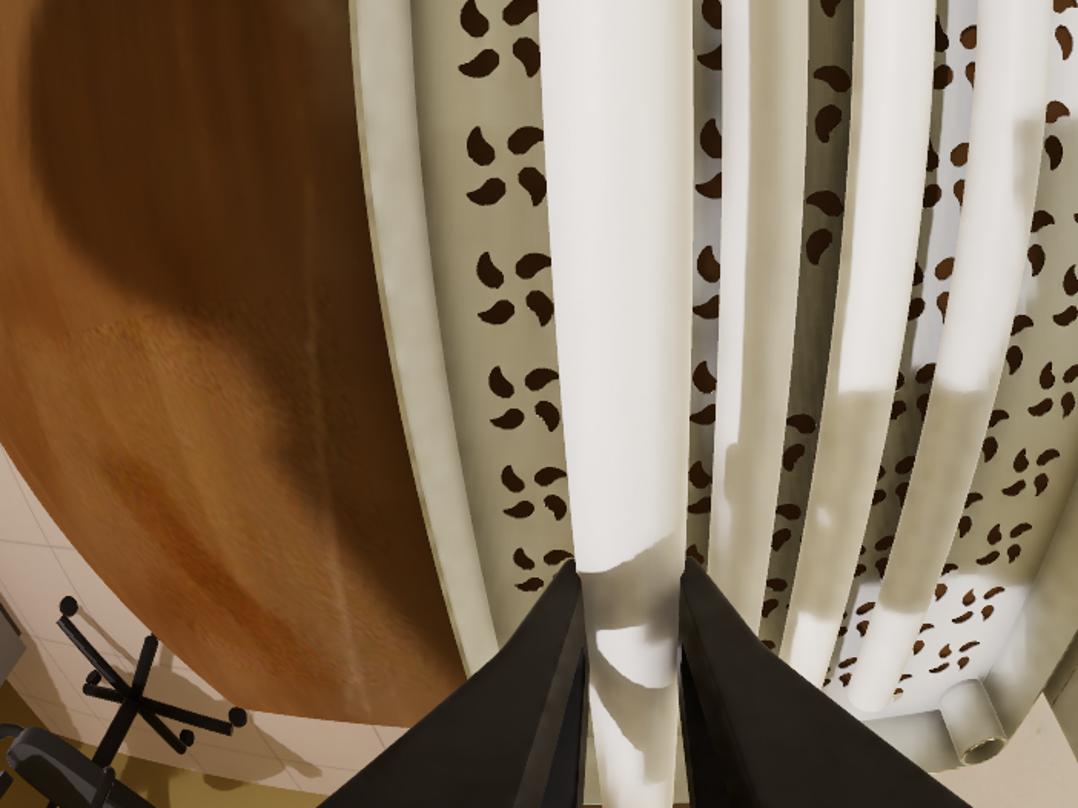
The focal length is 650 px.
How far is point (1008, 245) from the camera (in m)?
0.124
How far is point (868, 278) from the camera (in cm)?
13.0
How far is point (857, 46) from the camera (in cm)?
11.0
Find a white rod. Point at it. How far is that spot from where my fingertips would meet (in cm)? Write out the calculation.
Where the fingertips would meet: at (631, 584), depth ≈ 11.1 cm
White rod: at (618, 329), depth ≈ 7.3 cm
Ahead = object depth − fingertip depth = 7.3 − 11.1 = -3.8 cm
Right of the fingertips ≈ -0.1 cm
Down from the fingertips ≈ -3.8 cm
Distance = √(ahead² + right² + down²) = √((-3.8)² + (-0.1)² + (-3.8)²) = 5.4 cm
